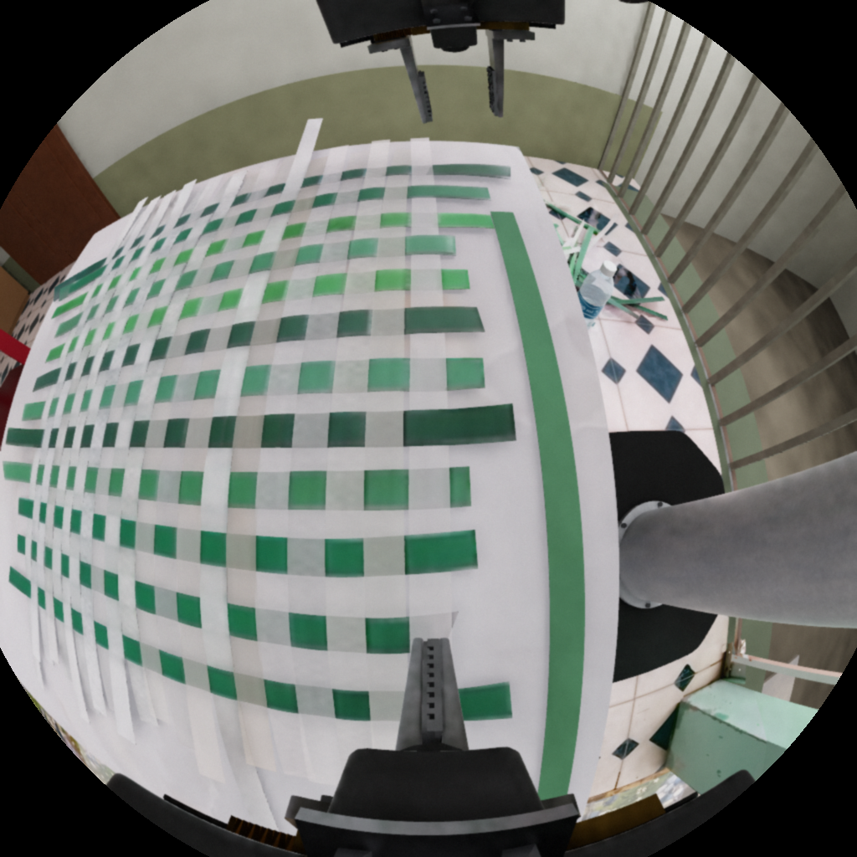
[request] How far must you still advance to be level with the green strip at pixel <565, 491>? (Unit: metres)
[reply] 0.048 m in the pointing direction.
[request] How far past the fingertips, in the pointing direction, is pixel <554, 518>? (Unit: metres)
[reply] Pixel <554, 518> is 0.043 m ahead.
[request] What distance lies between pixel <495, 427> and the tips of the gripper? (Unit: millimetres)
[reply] Distance is 100 mm.
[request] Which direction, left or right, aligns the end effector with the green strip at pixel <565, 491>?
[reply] Right, judging by the image.
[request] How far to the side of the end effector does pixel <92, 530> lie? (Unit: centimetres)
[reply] 22.1 cm left, approximately.
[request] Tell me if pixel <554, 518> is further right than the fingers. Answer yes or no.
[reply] yes
